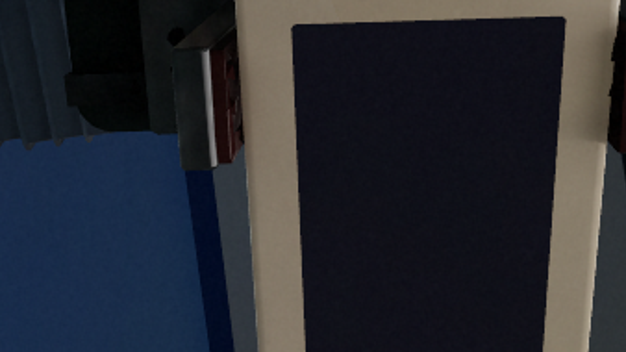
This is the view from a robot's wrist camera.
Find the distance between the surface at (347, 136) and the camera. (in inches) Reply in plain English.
Estimated at 5.7in.
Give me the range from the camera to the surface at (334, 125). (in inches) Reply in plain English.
Close to 5.7in.
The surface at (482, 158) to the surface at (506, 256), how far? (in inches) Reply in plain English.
It comes to 0.6in.
